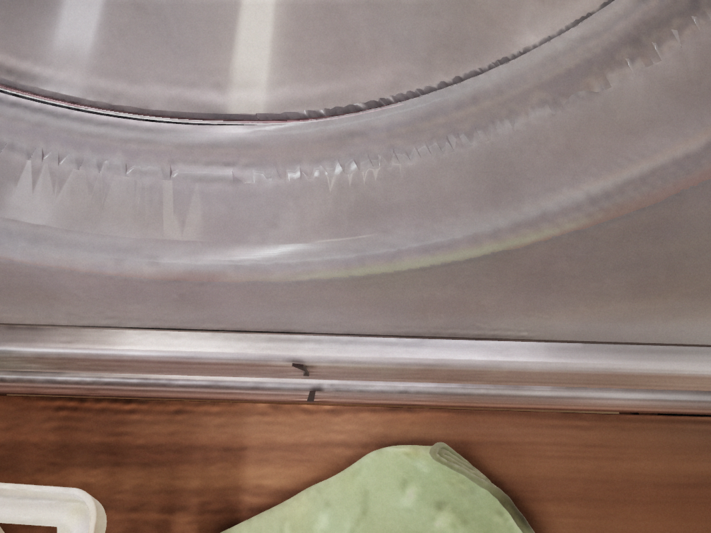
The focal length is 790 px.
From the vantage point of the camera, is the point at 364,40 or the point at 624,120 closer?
the point at 624,120

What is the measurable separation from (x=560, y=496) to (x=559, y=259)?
0.339 ft

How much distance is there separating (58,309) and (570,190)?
0.489ft

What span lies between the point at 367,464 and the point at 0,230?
13.2 centimetres

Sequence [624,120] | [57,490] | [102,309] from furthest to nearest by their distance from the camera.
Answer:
[102,309], [57,490], [624,120]

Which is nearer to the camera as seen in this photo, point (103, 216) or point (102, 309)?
point (103, 216)

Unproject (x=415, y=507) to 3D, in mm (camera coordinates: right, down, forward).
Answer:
(19, 77, 252)

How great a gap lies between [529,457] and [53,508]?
0.151m

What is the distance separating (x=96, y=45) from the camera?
207 millimetres

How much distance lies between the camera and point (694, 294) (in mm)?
212

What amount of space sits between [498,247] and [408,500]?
102mm

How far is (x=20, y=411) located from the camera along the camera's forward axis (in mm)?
270

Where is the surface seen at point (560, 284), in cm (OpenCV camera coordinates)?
(5.4, 0.5, 20.9)

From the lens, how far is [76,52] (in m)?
0.204

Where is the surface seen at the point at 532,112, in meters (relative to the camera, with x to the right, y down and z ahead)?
(0.042, -0.036, 0.186)

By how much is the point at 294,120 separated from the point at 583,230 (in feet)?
0.255

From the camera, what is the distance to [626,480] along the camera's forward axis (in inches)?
10.43

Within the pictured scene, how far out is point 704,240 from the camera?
18.6cm

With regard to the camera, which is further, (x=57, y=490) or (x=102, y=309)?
(x=102, y=309)

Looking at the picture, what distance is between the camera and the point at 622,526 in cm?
25.8

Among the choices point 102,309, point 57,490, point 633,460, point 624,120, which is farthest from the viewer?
point 633,460

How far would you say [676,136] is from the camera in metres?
0.161

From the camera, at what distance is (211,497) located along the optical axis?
0.259 metres
